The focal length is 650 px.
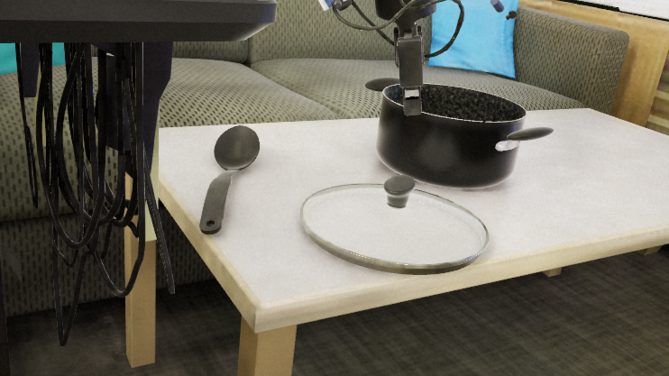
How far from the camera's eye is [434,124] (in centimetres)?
93.0

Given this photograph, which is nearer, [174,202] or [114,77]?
[114,77]

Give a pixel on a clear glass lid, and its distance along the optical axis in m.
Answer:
(348,222), 0.756 m

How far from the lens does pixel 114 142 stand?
18.99 inches

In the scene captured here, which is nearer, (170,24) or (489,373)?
(170,24)

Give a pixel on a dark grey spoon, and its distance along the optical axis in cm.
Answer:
(228, 147), 98.4 cm

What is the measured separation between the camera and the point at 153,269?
113.3 centimetres

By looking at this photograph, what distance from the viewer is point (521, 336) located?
4.702ft

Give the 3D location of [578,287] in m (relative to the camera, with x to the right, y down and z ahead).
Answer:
(0.626, 0.254, 1.678)

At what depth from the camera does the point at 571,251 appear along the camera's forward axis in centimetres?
83.7

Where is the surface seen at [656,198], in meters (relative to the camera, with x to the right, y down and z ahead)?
(0.512, 0.017, 1.038)

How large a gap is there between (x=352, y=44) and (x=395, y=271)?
4.276ft

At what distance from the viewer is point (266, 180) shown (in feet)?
3.027

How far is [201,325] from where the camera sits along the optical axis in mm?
1335

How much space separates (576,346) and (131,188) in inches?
39.07

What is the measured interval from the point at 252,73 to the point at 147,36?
4.430 ft

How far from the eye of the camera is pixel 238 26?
1.058 feet

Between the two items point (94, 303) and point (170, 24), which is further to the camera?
point (94, 303)

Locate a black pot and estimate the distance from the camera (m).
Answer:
[473, 143], 0.932 m

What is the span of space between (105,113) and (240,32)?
188 mm
